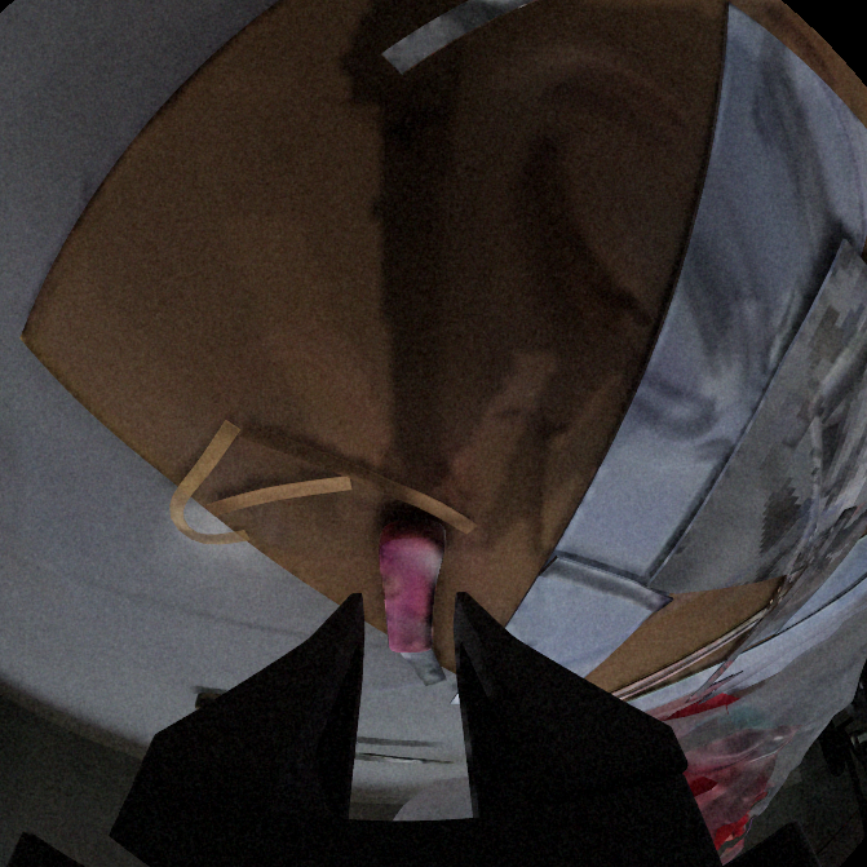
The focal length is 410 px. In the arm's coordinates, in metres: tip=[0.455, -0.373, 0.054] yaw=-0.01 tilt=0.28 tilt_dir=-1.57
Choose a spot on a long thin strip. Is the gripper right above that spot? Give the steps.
Long thin strip: pixel (699, 650)
Going straight down, the gripper lands at: (408, 585)
Gap right in the image ≈ 0.180 m
Gap up in the image ≈ -0.104 m
Image right, in the arm's axes = (cos(yaw), sin(yaw)) = (cos(-0.01), sin(-0.01)) = (1.000, -0.010)
Image up, in the arm's axes = (-sin(yaw), cos(yaw)) = (0.010, 1.000)
Move = gap right · image right + gap up · image up = 0.180 · (1.000, -0.010) + (-0.104) · (0.010, 1.000) = (0.179, -0.106) m
Goal = tip + move = (0.455, -0.373) + (0.179, -0.106) = (0.634, -0.479) m
Distance to move = √(0.179² + (-0.106)²) = 0.208 m
Lined up (within 0.02 m)? 0.208 ≥ 0.02, so no
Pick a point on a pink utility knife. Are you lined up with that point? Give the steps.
Pink utility knife: pixel (407, 607)
Going straight down, the gripper lands at: (408, 585)
Gap right in the image ≈ -0.001 m
Gap up in the image ≈ -0.014 m
Image right, in the arm's axes = (cos(yaw), sin(yaw)) = (cos(-0.01), sin(-0.01)) = (1.000, -0.010)
Image up, in the arm's axes = (-sin(yaw), cos(yaw)) = (0.010, 1.000)
Move = gap right · image right + gap up · image up = -0.001 · (1.000, -0.010) + (-0.014) · (0.010, 1.000) = (-0.001, -0.014) m
Goal = tip + move = (0.455, -0.373) + (-0.001, -0.014) = (0.454, -0.387) m
Distance to move = √((-0.001)² + (-0.014)²) = 0.014 m
Lined up (within 0.02 m)? 0.014 < 0.02, so yes
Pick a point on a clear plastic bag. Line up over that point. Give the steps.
Clear plastic bag: pixel (753, 733)
Going straight down, the gripper lands at: (408, 585)
Gap right in the image ≈ 0.335 m
Gap up in the image ≈ -0.247 m
Image right, in the arm's axes = (cos(yaw), sin(yaw)) = (cos(-0.01), sin(-0.01)) = (1.000, -0.010)
Image up, in the arm's axes = (-sin(yaw), cos(yaw)) = (0.010, 1.000)
Move = gap right · image right + gap up · image up = 0.335 · (1.000, -0.010) + (-0.247) · (0.010, 1.000) = (0.333, -0.250) m
Goal = tip + move = (0.455, -0.373) + (0.333, -0.250) = (0.788, -0.623) m
Distance to move = √(0.333² + (-0.250)²) = 0.416 m
Lined up before the move (within 0.02 m)? 0.416 ≥ 0.02, so no
